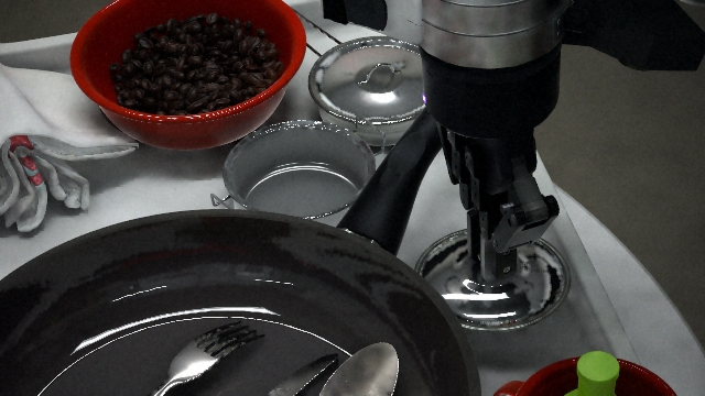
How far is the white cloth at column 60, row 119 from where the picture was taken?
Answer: ~47 inches.
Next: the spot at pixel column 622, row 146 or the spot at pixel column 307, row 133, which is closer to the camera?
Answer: The spot at pixel column 307, row 133.
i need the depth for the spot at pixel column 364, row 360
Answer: ~40 inches.
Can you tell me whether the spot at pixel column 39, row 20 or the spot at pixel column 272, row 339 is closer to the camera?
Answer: The spot at pixel column 272, row 339.
